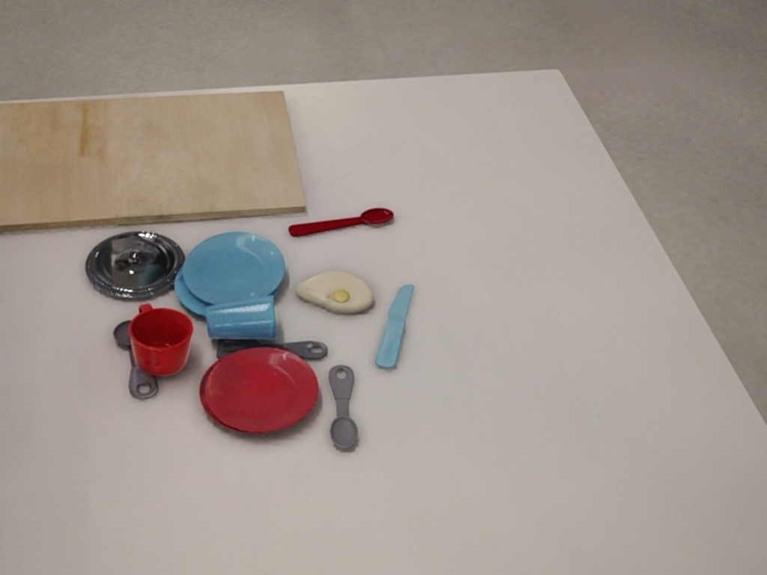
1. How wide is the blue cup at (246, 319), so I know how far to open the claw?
3.5 cm
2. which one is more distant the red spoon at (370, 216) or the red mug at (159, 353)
the red spoon
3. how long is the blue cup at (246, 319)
6.2 cm
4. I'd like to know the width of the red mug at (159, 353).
5.4 cm
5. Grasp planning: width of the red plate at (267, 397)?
9.9 cm
